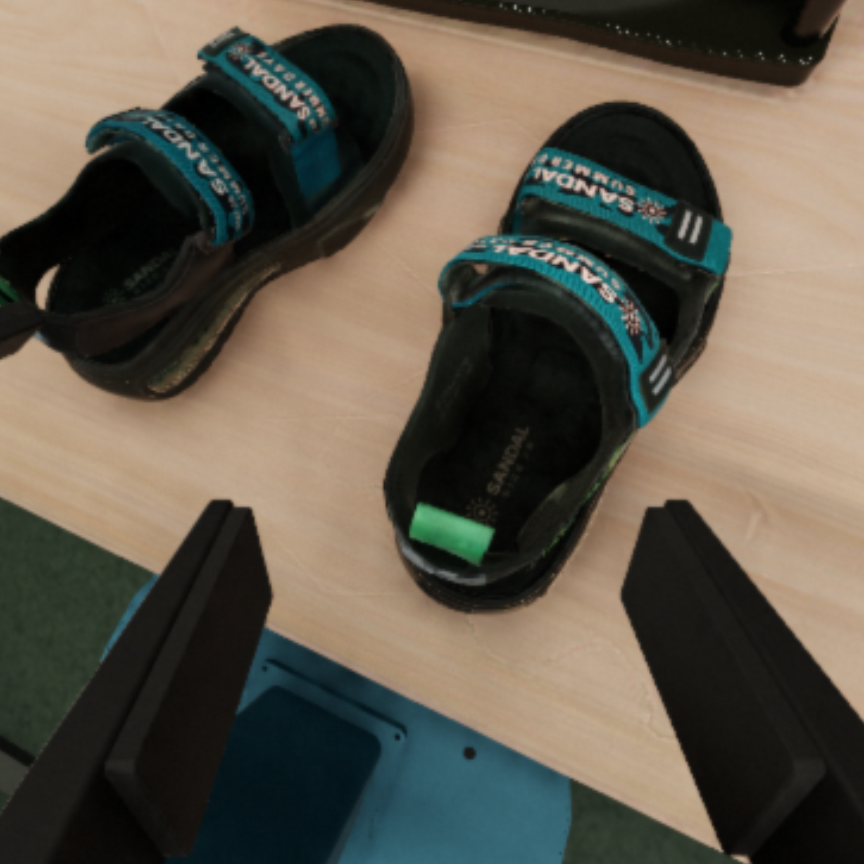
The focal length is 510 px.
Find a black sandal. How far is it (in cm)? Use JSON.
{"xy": [596, 320], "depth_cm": 12.4}
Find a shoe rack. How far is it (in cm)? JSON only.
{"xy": [750, 44], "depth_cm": 19.1}
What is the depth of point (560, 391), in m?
0.185
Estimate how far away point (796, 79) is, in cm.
19.4
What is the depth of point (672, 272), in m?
0.154
